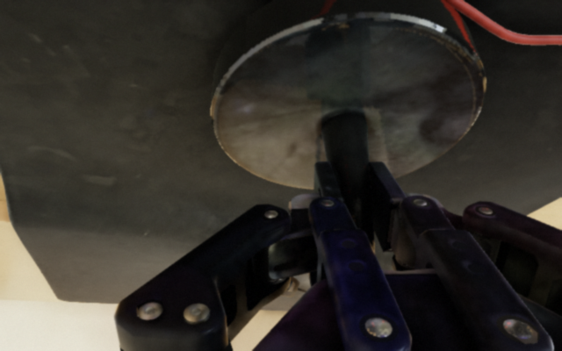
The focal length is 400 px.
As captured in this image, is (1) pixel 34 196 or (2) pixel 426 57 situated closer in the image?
(2) pixel 426 57

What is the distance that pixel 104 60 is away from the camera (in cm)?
18.6

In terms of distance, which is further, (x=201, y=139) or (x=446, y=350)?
(x=201, y=139)

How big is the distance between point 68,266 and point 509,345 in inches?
15.17

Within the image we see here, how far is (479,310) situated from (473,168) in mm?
223

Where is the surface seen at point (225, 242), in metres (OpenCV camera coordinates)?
(-0.015, 0.018, 0.107)

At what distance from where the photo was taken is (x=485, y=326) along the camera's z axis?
0.244ft

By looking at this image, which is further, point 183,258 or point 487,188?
point 487,188

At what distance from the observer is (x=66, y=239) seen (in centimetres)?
31.4

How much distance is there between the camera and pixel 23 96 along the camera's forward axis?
0.669 feet

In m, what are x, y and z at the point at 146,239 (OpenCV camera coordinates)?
(-0.108, 0.052, 0.320)

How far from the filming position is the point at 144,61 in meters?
0.19

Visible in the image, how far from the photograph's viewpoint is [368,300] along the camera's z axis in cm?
8.0

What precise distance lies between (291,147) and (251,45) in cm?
6.2

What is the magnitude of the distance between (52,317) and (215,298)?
552 millimetres

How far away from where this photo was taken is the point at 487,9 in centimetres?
16.8

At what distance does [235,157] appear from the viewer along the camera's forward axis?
199mm
